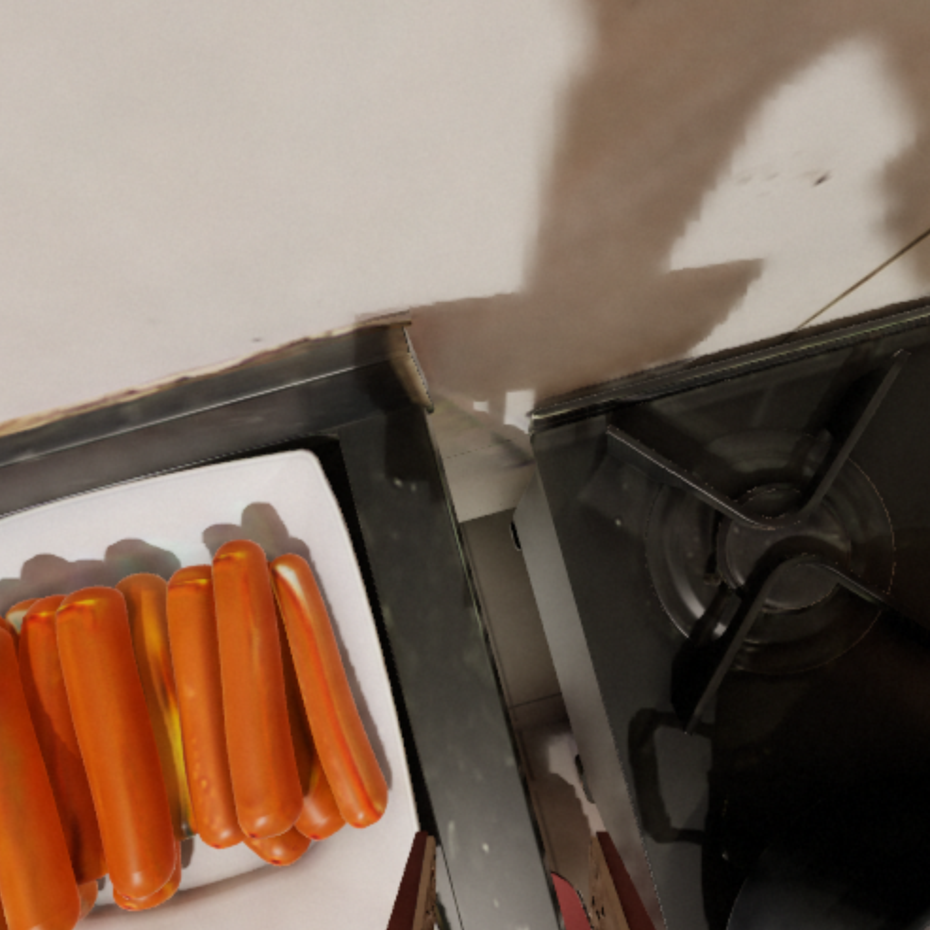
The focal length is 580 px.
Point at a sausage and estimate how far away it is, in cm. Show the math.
Pixel: (244, 670)
Opposite edges: (230, 541), (274, 835)
Size in the image = √((274 - 230)² + (835 - 541)²) = 297 px
Physical size ≈ 11.6 cm
Depth = focal length × physical size / size in the image = 580 × 11.6 / 297 = 22.7 cm
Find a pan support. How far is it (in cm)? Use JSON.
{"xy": [708, 670], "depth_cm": 33.9}
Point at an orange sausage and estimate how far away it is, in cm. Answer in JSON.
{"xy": [29, 859], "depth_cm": 21.6}
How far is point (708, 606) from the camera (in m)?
0.367
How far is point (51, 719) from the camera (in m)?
0.240
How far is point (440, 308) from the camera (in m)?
0.209
